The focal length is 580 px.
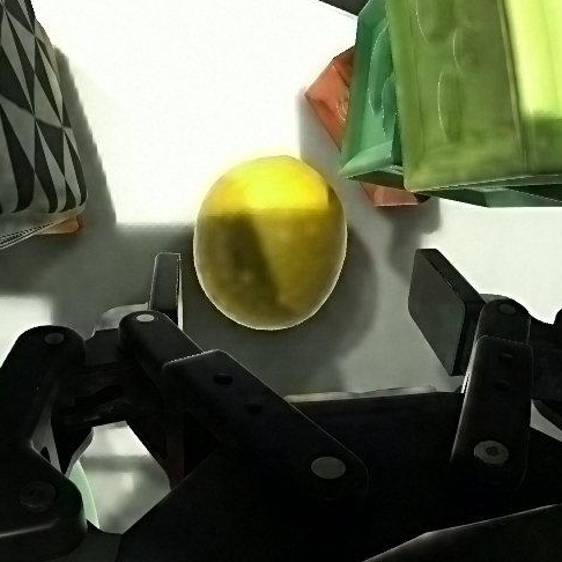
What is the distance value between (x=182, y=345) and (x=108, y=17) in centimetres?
16.3

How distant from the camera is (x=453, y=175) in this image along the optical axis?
9.6 centimetres

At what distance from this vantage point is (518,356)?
10.5 centimetres

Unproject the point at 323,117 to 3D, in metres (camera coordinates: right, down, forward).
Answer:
(0.018, -0.064, 0.223)

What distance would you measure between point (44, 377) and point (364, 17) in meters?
0.14

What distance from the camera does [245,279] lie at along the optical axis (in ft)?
0.59

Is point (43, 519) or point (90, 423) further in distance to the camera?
point (90, 423)

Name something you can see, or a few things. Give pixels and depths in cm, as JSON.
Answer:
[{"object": "yellow fruit", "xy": [243, 242], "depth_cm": 17.7}]

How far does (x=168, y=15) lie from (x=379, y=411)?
0.18 metres

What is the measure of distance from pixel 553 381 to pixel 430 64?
0.08 metres

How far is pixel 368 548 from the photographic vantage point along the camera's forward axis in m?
0.07

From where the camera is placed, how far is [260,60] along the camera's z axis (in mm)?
222

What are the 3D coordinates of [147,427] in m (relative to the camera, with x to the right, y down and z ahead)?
(-0.028, 0.032, 0.122)

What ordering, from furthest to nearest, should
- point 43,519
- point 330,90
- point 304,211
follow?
1. point 330,90
2. point 304,211
3. point 43,519

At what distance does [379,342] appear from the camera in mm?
241

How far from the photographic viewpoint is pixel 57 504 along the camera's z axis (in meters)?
0.07

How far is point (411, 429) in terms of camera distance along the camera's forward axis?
9.6cm

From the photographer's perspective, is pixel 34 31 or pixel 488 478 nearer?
pixel 488 478
